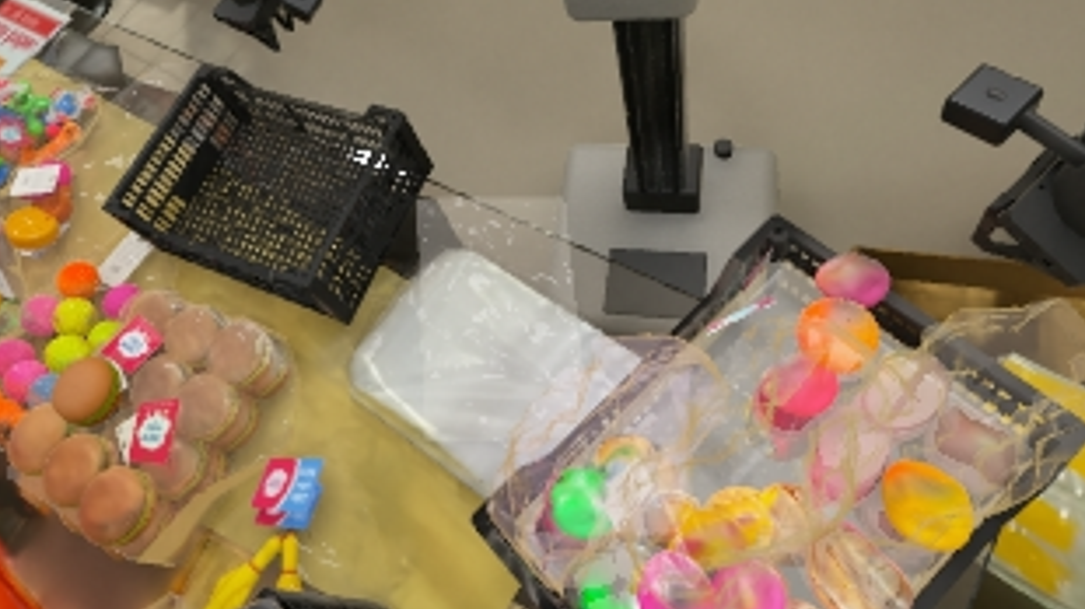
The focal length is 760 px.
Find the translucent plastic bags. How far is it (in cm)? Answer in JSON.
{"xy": [386, 372], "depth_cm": 99.1}
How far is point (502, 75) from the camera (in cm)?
221.5
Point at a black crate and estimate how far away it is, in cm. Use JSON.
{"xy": [309, 288], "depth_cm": 96.0}
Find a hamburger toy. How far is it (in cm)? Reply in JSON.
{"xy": [127, 519], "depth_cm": 86.8}
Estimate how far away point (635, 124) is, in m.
1.371
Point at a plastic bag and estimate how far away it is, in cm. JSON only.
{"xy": [810, 453], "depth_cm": 42.6}
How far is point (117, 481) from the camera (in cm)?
88.9
